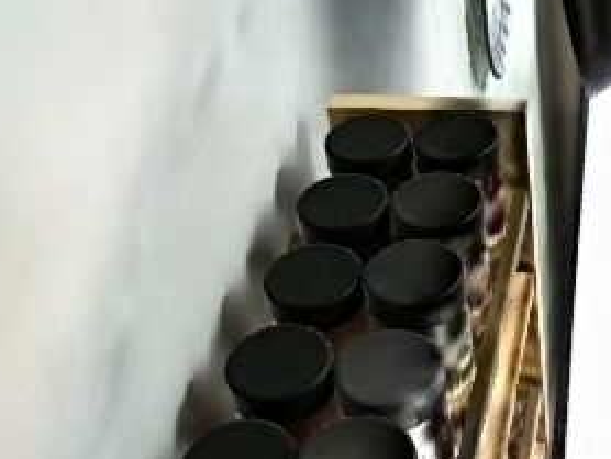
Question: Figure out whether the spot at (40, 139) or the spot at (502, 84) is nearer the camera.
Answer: spot at (40, 139)

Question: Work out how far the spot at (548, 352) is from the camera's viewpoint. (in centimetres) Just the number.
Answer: 220.4

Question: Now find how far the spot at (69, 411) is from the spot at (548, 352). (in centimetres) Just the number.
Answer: 191.7

